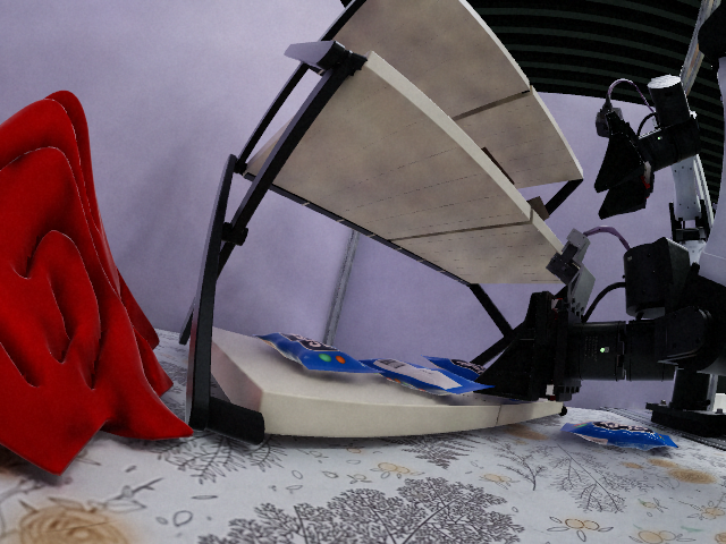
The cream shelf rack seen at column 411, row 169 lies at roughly 11in from the camera.
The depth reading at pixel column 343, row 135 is 10in.
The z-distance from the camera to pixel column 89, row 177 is 4in.
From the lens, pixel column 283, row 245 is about 26in away.
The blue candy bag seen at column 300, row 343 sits 10in from the camera.
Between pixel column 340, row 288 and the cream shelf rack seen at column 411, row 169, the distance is 25in.
